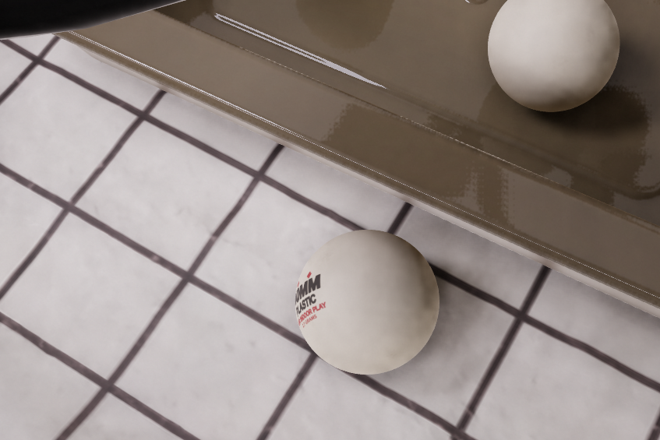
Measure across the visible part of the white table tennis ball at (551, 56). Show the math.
Physical size ≈ 3.8 cm
Endpoints: (488, 56), (618, 56)
Size in pixels = 618 - 488 = 130 px
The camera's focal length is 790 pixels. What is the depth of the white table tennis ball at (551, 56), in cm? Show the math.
Depth = focal length · physical size / size in pixels = 790 · 3.8 / 130 = 23.1 cm
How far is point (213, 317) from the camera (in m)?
0.241
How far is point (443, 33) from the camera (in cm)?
27.6
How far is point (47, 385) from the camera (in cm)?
23.3
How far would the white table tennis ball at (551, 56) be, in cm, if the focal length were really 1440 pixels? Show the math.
Depth = focal length · physical size / size in pixels = 1440 · 3.8 / 130 = 42.1 cm
